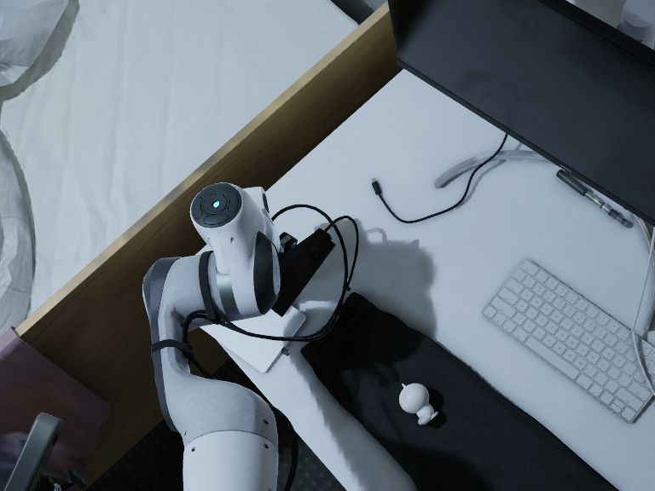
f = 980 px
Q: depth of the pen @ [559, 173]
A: Depth: 1.56 m.
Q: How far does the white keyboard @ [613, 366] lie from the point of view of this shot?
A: Roughly 1.45 m.
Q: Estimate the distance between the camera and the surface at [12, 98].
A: Looks like 2.20 m.
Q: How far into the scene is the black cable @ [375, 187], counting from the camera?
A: The black cable @ [375, 187] sits about 1.63 m away.
